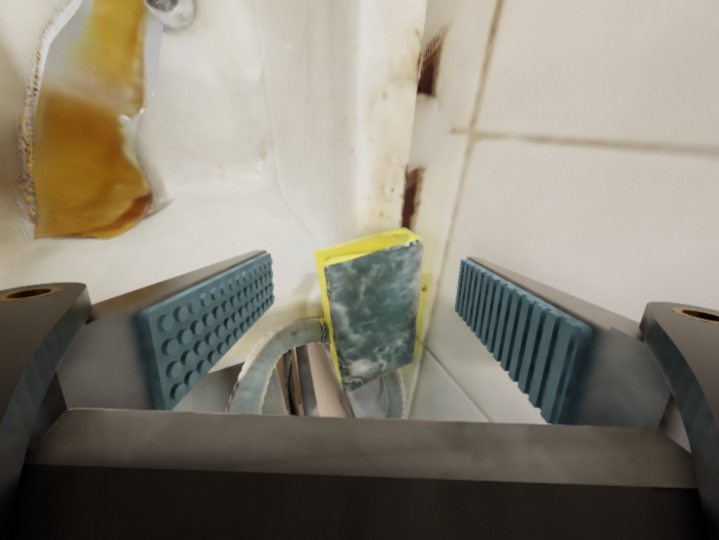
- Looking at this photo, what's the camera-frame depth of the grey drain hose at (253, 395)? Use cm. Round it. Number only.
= 14
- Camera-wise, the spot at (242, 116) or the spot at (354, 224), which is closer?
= spot at (354, 224)
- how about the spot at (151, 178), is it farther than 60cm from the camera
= No.
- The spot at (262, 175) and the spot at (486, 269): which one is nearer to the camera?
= spot at (486, 269)
